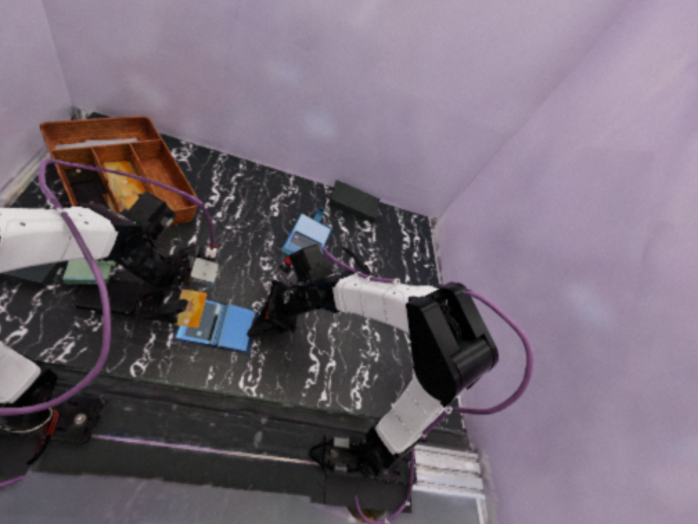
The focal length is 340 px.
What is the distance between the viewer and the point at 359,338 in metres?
0.853

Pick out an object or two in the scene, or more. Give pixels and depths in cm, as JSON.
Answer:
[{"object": "blue card holder", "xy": [229, 338], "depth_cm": 70.7}, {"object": "brown woven divided tray", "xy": [154, 165], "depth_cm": 90.1}, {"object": "black box", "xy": [364, 201], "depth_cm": 112.1}]

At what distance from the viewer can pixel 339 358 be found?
802 millimetres

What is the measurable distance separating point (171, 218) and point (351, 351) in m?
0.496

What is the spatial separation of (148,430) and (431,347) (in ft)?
1.710

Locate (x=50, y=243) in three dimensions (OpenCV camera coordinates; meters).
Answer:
(-0.329, -0.020, 0.351)

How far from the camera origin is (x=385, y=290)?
503mm

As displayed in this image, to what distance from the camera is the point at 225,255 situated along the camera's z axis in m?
0.834

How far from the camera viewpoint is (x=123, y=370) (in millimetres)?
609

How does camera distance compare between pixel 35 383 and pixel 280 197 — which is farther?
pixel 280 197

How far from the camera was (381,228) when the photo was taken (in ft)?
3.676

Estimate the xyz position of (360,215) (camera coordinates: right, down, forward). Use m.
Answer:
(0.033, -0.146, 1.095)

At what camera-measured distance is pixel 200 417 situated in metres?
0.621

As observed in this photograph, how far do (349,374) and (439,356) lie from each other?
1.378 feet

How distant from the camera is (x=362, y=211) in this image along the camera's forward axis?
1.088 metres

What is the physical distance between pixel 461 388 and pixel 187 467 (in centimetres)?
48.8

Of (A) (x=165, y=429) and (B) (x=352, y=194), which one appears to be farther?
(B) (x=352, y=194)

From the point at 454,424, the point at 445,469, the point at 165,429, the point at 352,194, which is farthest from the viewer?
the point at 352,194
